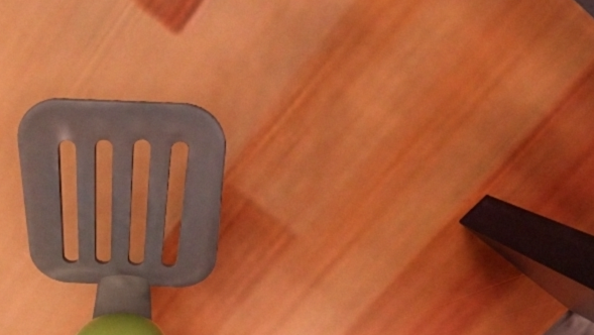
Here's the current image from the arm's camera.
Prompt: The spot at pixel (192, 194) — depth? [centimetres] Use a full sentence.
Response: The distance between the lens and the spot at pixel (192, 194) is 6.9 centimetres.

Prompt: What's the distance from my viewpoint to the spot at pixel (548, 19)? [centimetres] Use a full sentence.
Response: The range from the camera to the spot at pixel (548, 19) is 13.2 centimetres.

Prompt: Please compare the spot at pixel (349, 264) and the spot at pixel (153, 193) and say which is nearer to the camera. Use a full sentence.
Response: Comparing the spot at pixel (349, 264) with the spot at pixel (153, 193), the nearer to the camera is the spot at pixel (153, 193).

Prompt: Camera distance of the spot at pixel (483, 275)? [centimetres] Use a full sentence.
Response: Along the camera's viewing axis, the spot at pixel (483, 275) is 14.2 centimetres out.

